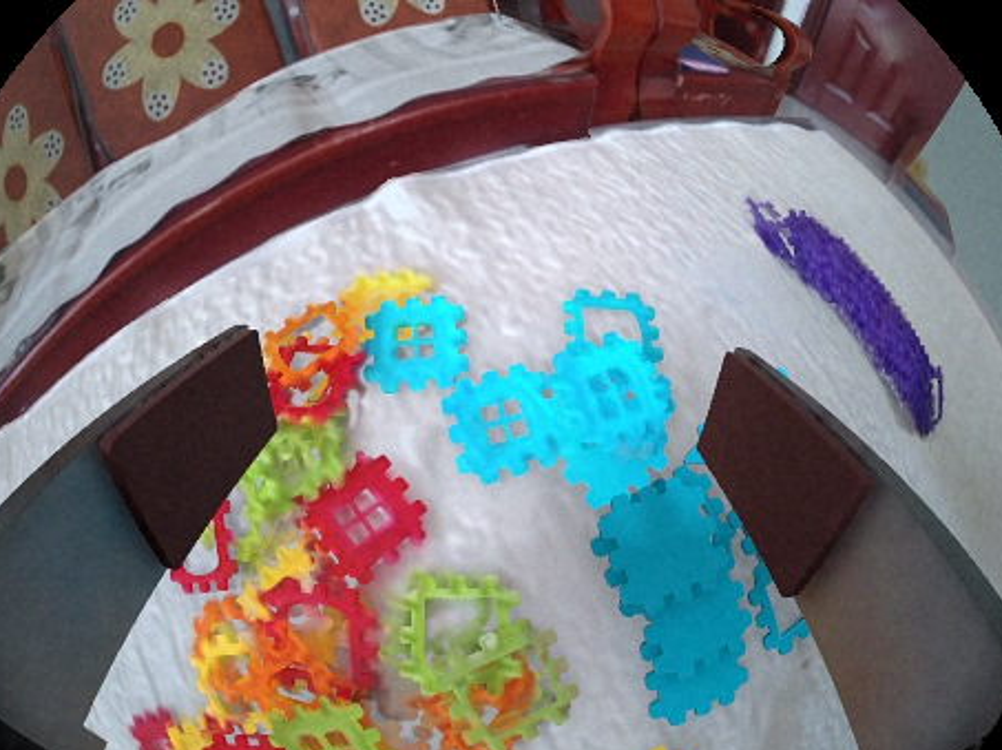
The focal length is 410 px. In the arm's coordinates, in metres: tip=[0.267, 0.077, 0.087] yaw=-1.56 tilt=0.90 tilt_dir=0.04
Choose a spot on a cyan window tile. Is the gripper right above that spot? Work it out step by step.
Cyan window tile: at (450, 366)
Where the gripper would land: (492, 498)
Gap right in the image: about -0.023 m
Gap up in the image: about 0.066 m
Image right, in the arm's axes = (cos(yaw), sin(yaw)) = (cos(-1.56), sin(-1.56)) = (0.011, -1.000)
Image up, in the arm's axes = (-sin(yaw), cos(yaw)) = (1.000, 0.011)
Move = gap right * image right + gap up * image up = -0.023 * (0.011, -1.000) + 0.066 * (1.000, 0.011) = (0.066, 0.024) m
New position = tip + move = (0.267, 0.077) + (0.066, 0.024) = (0.333, 0.101) m
Distance to move = sqrt(0.066^2 + 0.024^2) = 0.070 m
Lined up (within 0.02 m)? 0.070 >= 0.02, so no
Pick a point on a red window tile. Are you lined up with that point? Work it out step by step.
Red window tile: at (390, 536)
Where the gripper would land: (492, 498)
Gap right in the image: about -0.045 m
Gap up in the image: about -0.021 m
Image right, in the arm's axes = (cos(yaw), sin(yaw)) = (cos(-1.56), sin(-1.56)) = (0.011, -1.000)
Image up, in the arm's axes = (-sin(yaw), cos(yaw)) = (1.000, 0.011)
Move = gap right * image right + gap up * image up = -0.045 * (0.011, -1.000) + (-0.021) * (1.000, 0.011) = (-0.021, 0.045) m
New position = tip + move = (0.267, 0.077) + (-0.021, 0.045) = (0.246, 0.122) m
Distance to move = sqrt((-0.021)^2 + 0.045^2) = 0.050 m
Lined up (within 0.02 m)? 0.050 >= 0.02, so no
